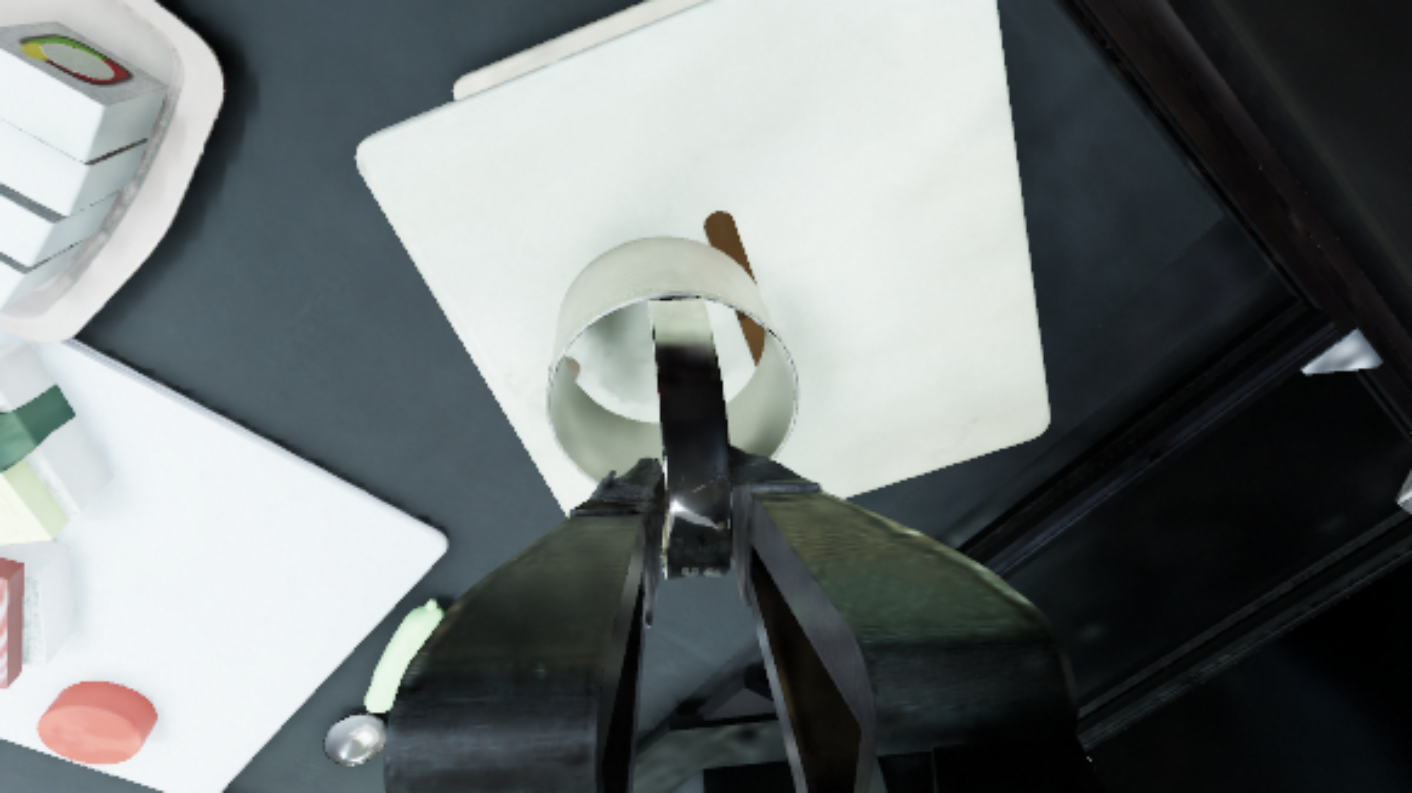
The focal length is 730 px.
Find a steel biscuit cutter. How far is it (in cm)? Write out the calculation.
Position in the image: (595, 440)
Edges: (587, 479), (773, 320)
Size in the image = sqrt((773 - 587)^2 + (479 - 320)^2) = 245 px
Real size ≈ 5.7 cm
Depth = focal length * real size / size in the image = 730 * 5.7 / 245 = 17.0 cm
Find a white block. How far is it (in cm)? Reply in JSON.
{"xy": [15, 149], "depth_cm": 22.9}
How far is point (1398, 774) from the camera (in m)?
0.366
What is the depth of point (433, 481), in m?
0.351
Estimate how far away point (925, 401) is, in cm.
21.6
